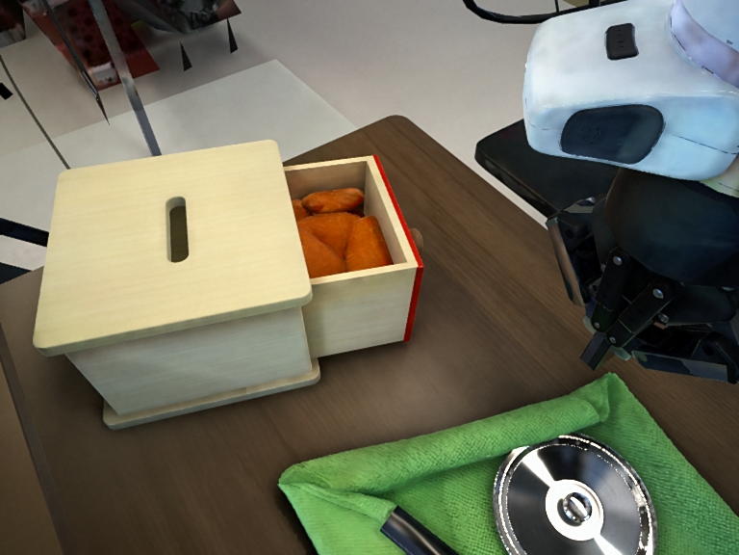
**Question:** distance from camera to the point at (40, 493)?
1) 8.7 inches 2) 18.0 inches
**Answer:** 1

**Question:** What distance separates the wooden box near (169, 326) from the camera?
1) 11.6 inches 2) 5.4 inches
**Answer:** 1

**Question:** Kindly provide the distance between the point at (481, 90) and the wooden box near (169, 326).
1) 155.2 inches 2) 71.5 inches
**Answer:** 2

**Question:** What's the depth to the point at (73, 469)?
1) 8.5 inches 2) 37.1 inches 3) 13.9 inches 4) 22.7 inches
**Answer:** 3

